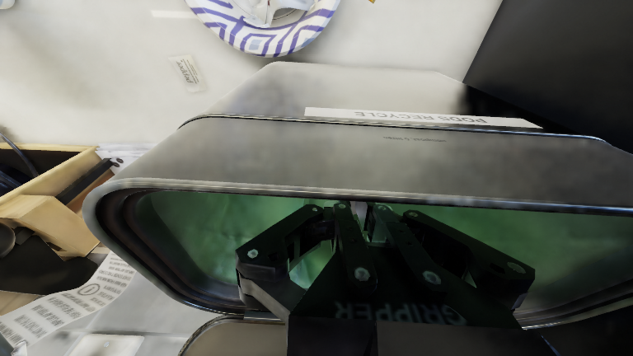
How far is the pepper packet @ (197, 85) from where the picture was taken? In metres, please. Approx. 0.233 m.
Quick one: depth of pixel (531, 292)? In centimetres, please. Approx. 12.4 cm.
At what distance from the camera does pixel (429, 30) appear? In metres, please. Approx. 0.193 m.
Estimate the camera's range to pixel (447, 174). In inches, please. Approx. 2.4 in.
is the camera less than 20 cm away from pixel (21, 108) No.
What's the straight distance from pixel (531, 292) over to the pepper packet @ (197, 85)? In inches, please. Approx. 14.4 in.
